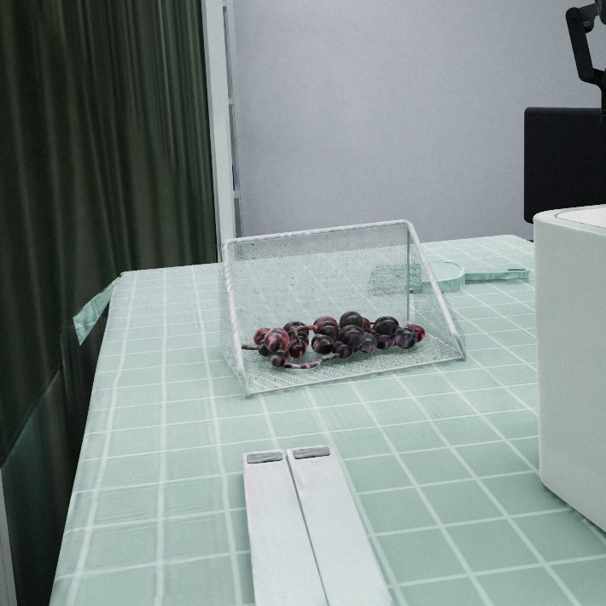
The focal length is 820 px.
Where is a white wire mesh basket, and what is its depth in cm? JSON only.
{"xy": [225, 244], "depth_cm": 75.3}
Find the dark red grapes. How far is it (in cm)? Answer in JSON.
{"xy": [277, 349], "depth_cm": 71.2}
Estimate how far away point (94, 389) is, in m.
0.711
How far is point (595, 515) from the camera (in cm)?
44.3
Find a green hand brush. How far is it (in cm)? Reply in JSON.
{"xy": [453, 274], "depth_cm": 99.8}
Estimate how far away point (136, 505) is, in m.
0.500
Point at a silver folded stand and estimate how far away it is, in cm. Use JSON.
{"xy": [310, 507], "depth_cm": 45.4}
